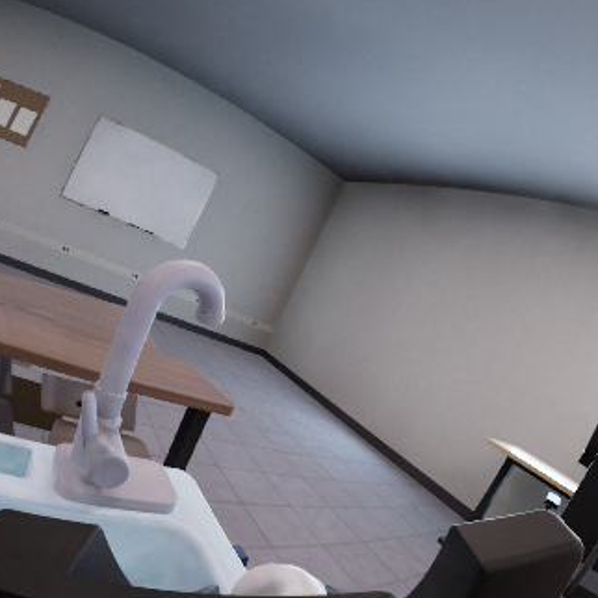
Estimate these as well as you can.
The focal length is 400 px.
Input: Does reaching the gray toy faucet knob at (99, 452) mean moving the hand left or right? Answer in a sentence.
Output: The side of the gripper that the gray toy faucet knob at (99, 452) is on is the left.
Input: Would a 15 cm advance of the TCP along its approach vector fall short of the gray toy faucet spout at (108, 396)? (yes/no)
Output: No.
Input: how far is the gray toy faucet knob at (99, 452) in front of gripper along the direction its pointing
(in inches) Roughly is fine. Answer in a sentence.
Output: The forward offset of the gray toy faucet knob at (99, 452) from the gripper's fingertips along the approach axis is 3 in.
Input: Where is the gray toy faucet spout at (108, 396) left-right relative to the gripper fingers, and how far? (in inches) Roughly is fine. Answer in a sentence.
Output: The left-right offset of the gray toy faucet spout at (108, 396) with respect to the end effector is 4 in left.
